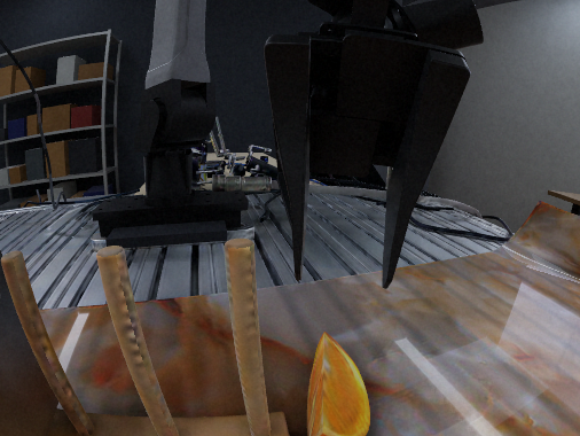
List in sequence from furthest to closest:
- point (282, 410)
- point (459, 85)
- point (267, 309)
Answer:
point (267, 309)
point (282, 410)
point (459, 85)

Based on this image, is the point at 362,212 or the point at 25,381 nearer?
the point at 25,381

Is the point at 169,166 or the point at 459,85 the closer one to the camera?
the point at 459,85

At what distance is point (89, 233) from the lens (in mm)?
404

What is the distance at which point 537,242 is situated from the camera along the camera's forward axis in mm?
359

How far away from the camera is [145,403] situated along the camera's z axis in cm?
9.8

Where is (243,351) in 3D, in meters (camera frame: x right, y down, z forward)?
(-0.017, 0.045, 0.099)

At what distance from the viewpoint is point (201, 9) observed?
30.5 cm

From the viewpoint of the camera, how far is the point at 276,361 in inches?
7.36

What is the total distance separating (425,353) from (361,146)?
149 millimetres

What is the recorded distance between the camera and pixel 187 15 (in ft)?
0.96

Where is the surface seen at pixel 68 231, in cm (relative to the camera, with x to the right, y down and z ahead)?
(-35.9, 1.3, 41.6)

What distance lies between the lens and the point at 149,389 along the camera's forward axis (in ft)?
0.32

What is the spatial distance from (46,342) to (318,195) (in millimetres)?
600

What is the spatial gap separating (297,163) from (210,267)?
0.20 meters

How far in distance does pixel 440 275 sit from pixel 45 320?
39.4 cm

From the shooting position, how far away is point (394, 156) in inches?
7.78
